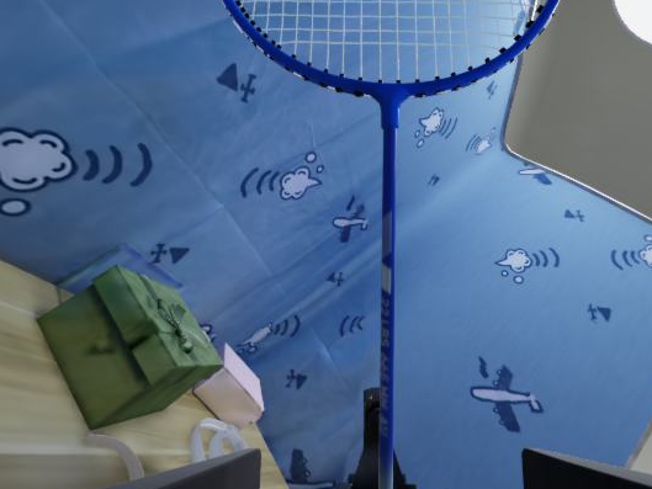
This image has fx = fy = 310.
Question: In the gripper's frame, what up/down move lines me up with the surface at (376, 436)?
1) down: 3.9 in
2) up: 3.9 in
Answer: 1

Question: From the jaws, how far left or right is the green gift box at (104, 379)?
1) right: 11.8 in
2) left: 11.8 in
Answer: 2

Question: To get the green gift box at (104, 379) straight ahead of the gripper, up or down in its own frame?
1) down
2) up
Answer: 1

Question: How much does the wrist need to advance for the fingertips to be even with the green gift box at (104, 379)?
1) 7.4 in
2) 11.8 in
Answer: 2

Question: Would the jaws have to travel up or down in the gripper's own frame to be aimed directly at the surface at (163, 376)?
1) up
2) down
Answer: 2

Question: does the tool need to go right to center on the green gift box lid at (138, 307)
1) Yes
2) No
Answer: 2

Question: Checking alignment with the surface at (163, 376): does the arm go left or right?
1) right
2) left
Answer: 2

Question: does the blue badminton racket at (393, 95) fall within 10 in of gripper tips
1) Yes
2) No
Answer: 1

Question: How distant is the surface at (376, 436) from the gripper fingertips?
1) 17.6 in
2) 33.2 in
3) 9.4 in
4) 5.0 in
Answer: 3

